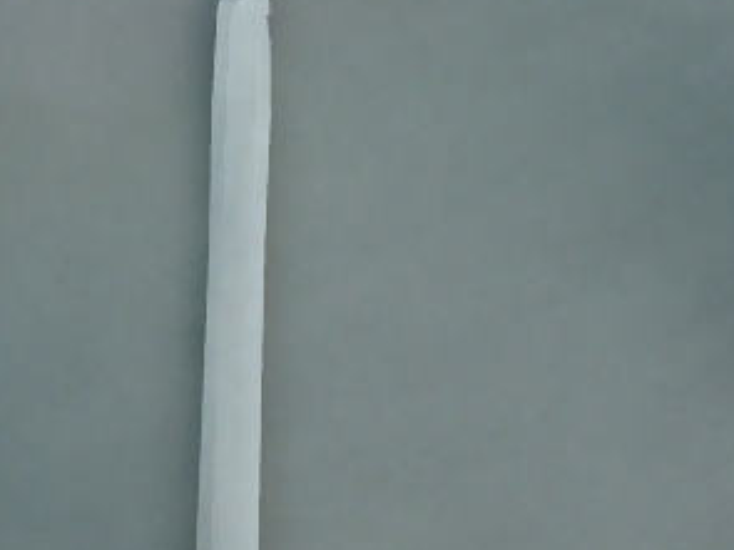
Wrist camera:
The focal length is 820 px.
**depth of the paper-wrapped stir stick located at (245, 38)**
about 15.6 cm

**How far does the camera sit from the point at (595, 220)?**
about 14.6 cm

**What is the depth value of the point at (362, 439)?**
about 12.5 cm

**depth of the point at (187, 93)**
about 15.2 cm

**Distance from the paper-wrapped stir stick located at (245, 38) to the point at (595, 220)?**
about 7.0 cm

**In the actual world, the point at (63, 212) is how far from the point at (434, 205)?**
about 6.3 cm

